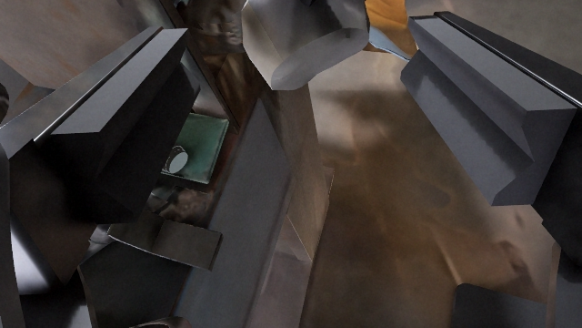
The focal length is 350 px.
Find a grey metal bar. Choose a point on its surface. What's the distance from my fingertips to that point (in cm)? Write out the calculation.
Where the fingertips would meet: pixel (298, 46), depth: about 11.5 cm
Grey metal bar: pixel (155, 230), depth: about 36.5 cm
Forward = object depth - fingertip depth = 36.5 - 11.5 = 25.0 cm
Right of the fingertips: about -14.3 cm
Down from the fingertips: about 10.8 cm
Distance = sqrt(forward^2 + right^2 + down^2) = sqrt(25.0^2 + (-14.3)^2 + 10.8^2) = 30.8 cm
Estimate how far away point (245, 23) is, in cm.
11.9
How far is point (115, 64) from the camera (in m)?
0.077
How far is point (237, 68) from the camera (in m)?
0.388
